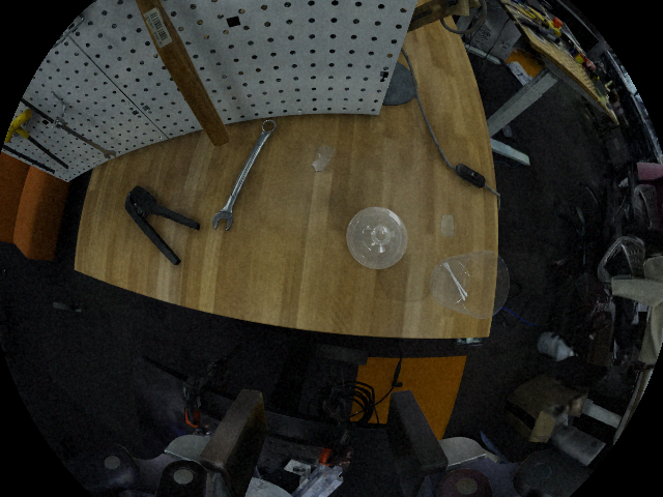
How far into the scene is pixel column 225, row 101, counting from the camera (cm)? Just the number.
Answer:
30.4
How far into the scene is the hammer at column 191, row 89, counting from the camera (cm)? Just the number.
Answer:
19.4
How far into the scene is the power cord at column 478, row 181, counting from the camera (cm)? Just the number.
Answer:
35.4
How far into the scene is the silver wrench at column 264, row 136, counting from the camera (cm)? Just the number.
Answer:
35.7
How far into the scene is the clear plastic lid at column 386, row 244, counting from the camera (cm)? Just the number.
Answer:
32.9
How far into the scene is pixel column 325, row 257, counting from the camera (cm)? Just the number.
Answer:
34.8
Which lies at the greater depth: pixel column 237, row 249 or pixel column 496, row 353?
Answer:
pixel column 496, row 353
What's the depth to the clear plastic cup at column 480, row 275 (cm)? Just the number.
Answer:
32.0
